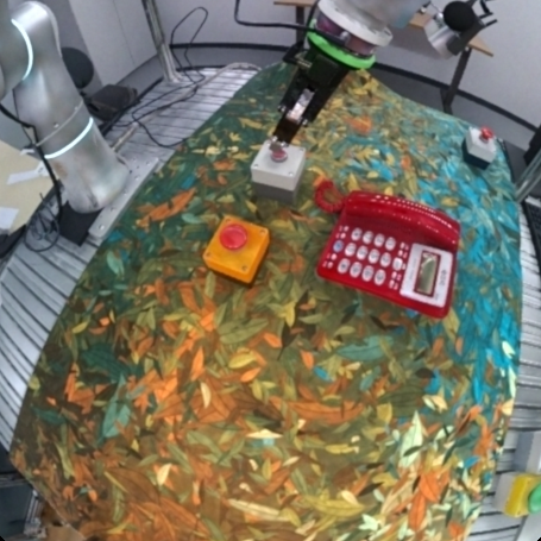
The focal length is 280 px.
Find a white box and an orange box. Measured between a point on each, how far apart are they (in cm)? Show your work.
White box: pixel (274, 178), depth ≈ 45.3 cm
Orange box: pixel (231, 252), depth ≈ 38.4 cm
Gap in the image plane ≈ 13.3 cm
Depth gap = 45.3 − 38.4 = 6.9 cm
Total distance = √(gap in the image plane² + depth gap²) = √(13.3² + 6.9²) = 15.0 cm
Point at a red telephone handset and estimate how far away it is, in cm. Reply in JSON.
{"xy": [432, 218], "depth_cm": 37.1}
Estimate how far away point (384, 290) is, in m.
0.360
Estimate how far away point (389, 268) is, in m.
0.377
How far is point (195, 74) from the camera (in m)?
0.812
